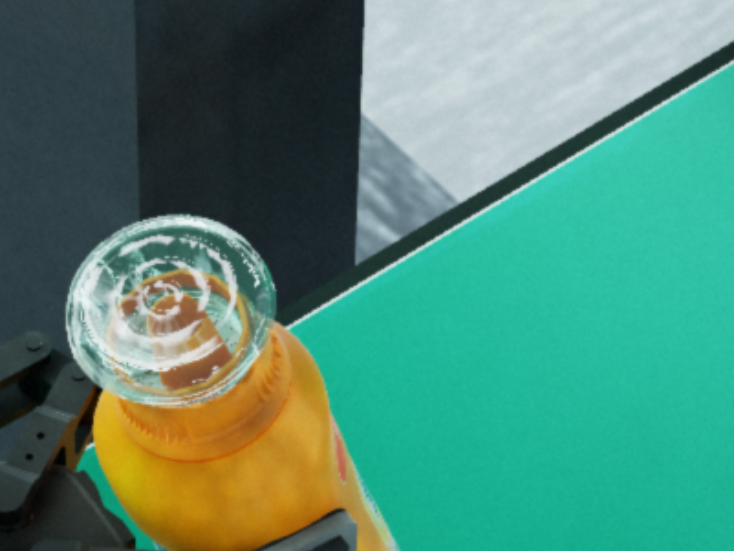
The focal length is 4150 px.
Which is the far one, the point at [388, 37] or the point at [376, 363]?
point at [388, 37]
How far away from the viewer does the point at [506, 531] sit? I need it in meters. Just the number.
1.55
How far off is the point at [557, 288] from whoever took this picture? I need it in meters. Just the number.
1.63
